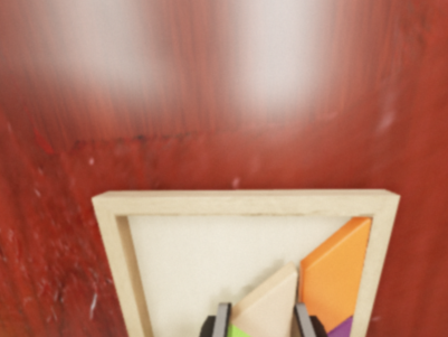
From where the fingers are now, what move reaches the light wooden tangram tray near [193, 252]? Give all three directions.
I'd say 4.1 centimetres to the left, 2.5 centimetres up and 2.6 centimetres forward.
